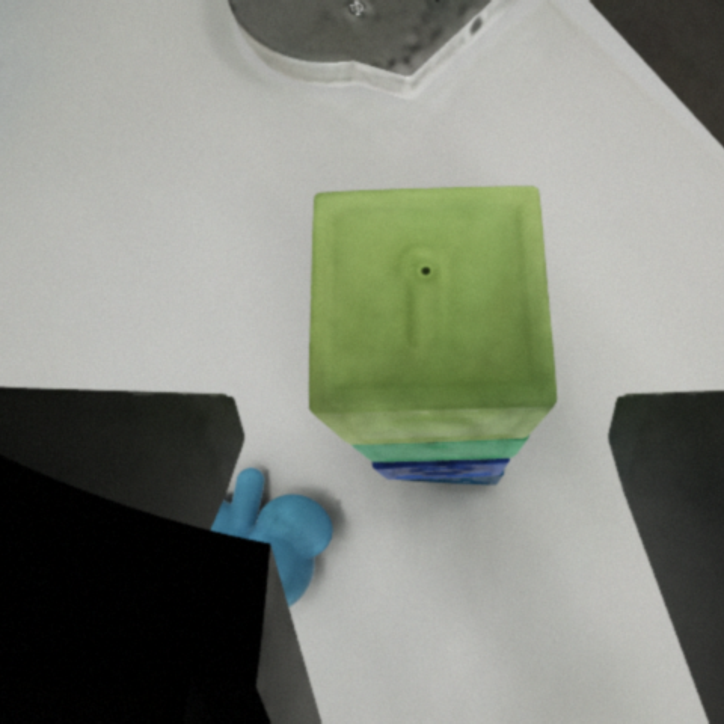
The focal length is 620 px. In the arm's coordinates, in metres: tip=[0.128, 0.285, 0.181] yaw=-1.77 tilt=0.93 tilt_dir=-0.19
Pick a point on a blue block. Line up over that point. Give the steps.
Blue block: at (441, 472)
Where the gripper would land: (442, 475)
Offset right in the image ≈ 0.000 m
Offset up in the image ≈ 0.001 m
Image right, in the arm's axes = (cos(yaw), sin(yaw)) = (cos(-1.77), sin(-1.77)) = (-0.198, -0.980)
Image up, in the arm's axes = (-sin(yaw), cos(yaw)) = (0.980, -0.198)
Move = offset right · image right + offset up · image up = 0.000 · (-0.198, -0.980) + 0.001 · (0.980, -0.198) = (0.001, 0.000) m
Goal = tip + move = (0.128, 0.285) + (0.001, 0.000) = (0.129, 0.285) m
Distance to move = √(0.001² + 0.000²) = 0.001 m
Lined up before the move (within 0.02 m)? 0.001 < 0.02, so yes
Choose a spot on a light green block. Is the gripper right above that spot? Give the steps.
Light green block: at (451, 343)
Where the gripper would land: (442, 475)
Offset right in the image ≈ 0.005 m
Offset up in the image ≈ 0.018 m
Image right, in the arm's axes = (cos(yaw), sin(yaw)) = (cos(-1.77), sin(-1.77)) = (-0.198, -0.980)
Image up, in the arm's axes = (-sin(yaw), cos(yaw)) = (0.980, -0.198)
Move = offset right · image right + offset up · image up = 0.005 · (-0.198, -0.980) + 0.018 · (0.980, -0.198) = (0.017, -0.008) m
Goal = tip + move = (0.128, 0.285) + (0.017, -0.008) = (0.145, 0.277) m
Distance to move = √(0.017² + (-0.008)²) = 0.019 m
Lined up (within 0.02 m)? 0.019 < 0.02, so yes
